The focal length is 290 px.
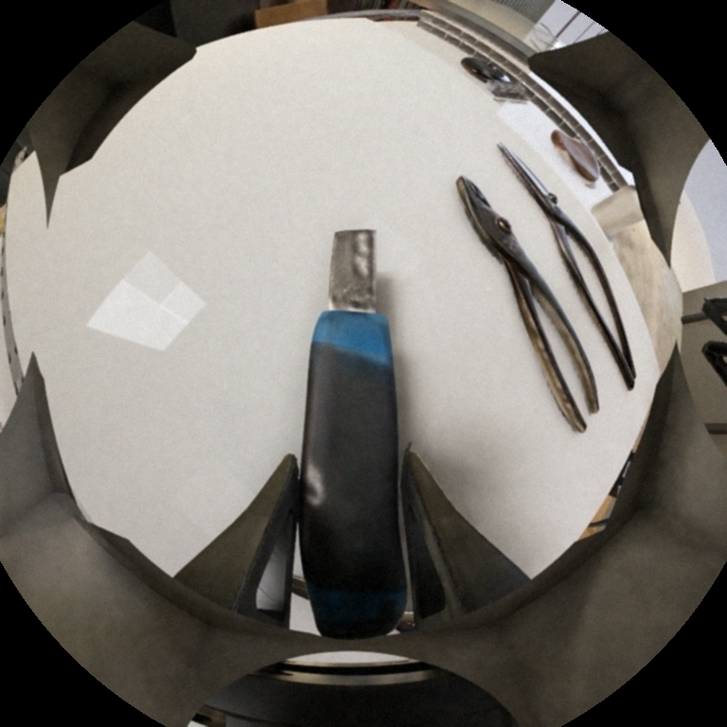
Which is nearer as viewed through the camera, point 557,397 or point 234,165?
point 234,165

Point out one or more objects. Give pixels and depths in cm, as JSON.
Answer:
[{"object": "dark metal pliers", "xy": [498, 230], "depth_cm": 15.8}, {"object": "dark metal tin snips", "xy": [542, 197], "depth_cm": 17.8}, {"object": "black disc", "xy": [467, 62], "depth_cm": 22.0}]

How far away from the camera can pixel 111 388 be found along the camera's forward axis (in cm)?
11.1

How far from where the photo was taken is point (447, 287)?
157mm

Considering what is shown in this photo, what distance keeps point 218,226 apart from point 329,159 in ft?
0.269

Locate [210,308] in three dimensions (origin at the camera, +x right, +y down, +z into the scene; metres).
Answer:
(-0.077, -0.028, 0.127)

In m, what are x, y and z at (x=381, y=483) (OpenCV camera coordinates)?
(0.006, 0.042, 0.094)

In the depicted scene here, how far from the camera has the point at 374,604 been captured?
3.30 inches

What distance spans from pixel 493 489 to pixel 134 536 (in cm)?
21.8

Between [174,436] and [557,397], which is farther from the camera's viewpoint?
[557,397]

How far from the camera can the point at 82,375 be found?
10.6 cm

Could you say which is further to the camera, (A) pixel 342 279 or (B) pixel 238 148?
(B) pixel 238 148

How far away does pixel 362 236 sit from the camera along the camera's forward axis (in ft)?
0.374

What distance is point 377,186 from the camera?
15.4 cm

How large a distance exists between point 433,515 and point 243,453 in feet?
0.317

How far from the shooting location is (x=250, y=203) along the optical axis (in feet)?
0.445

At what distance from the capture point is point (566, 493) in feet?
0.552

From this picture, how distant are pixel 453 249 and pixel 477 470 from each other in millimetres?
135
